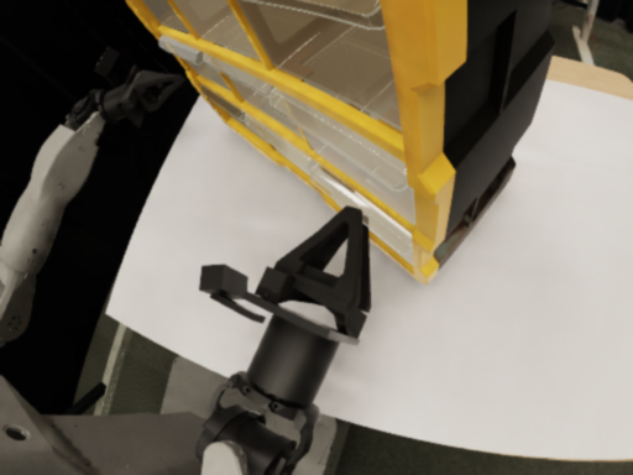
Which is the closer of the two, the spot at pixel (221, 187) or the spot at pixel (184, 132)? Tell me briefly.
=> The spot at pixel (221, 187) is closest.
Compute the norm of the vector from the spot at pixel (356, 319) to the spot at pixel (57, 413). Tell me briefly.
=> Close to 174.1 cm.
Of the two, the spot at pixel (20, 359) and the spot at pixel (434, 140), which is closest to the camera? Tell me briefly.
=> Should be the spot at pixel (434, 140).
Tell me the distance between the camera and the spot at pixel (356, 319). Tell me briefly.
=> Estimated at 25.2 cm.
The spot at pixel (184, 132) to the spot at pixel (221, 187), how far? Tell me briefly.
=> About 17.2 cm.
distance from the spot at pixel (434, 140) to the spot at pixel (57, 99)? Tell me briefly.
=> It's about 133.0 cm.
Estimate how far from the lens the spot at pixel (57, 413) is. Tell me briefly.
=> 108.2 cm from the camera.
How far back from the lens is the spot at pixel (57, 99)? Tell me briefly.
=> I'd say 86.2 cm.
